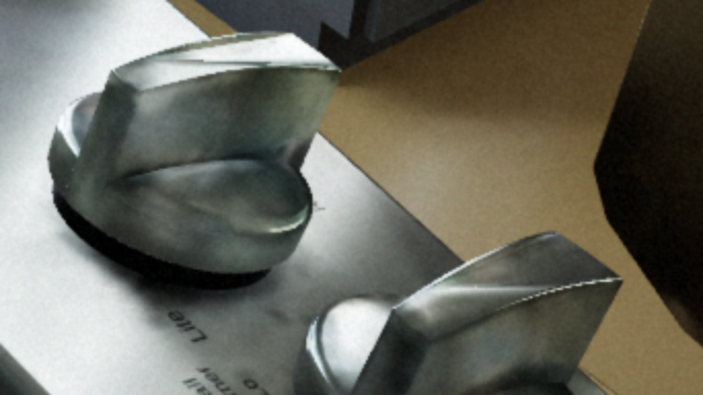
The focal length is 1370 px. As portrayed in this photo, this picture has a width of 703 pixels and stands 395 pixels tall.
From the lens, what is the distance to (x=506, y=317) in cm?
21.1

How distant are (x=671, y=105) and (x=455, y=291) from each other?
33.1cm

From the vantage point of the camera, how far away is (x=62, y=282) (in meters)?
0.233

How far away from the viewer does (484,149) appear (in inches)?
69.14

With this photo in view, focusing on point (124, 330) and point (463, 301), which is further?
point (124, 330)

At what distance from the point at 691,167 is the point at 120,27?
10.34 inches

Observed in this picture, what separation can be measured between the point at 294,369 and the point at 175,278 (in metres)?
0.034

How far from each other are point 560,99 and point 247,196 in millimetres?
1638

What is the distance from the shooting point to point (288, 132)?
26.7 cm

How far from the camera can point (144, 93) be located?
23.1 cm

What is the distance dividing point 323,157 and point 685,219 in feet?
0.834

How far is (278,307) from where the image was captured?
254mm

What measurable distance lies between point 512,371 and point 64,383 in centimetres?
7.2

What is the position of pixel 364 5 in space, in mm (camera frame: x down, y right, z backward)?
(-236, 16, -1689)

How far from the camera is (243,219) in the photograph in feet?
0.805

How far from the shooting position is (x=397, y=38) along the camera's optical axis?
1.895 meters

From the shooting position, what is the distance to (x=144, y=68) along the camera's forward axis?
0.236 m

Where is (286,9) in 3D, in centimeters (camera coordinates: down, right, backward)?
(-24.3, -8.4, -177.3)

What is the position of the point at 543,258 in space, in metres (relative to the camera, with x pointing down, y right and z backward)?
(0.010, 0.032, -0.231)
